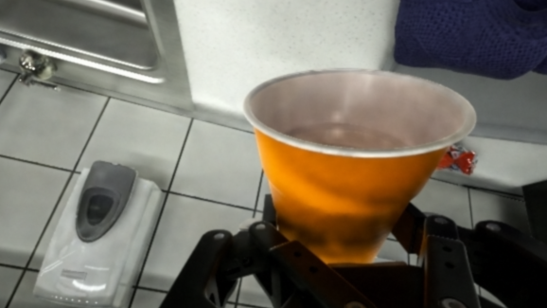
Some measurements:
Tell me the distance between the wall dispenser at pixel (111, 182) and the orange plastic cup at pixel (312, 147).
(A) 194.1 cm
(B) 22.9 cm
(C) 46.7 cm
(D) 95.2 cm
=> (C)
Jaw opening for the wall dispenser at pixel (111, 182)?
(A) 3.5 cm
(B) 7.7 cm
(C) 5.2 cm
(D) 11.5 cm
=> (B)
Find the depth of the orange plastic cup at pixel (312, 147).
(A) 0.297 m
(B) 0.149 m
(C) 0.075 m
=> (C)
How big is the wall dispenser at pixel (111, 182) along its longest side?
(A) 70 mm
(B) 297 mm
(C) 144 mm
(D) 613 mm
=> (C)
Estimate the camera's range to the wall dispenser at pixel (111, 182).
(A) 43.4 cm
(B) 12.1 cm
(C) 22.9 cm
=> (A)
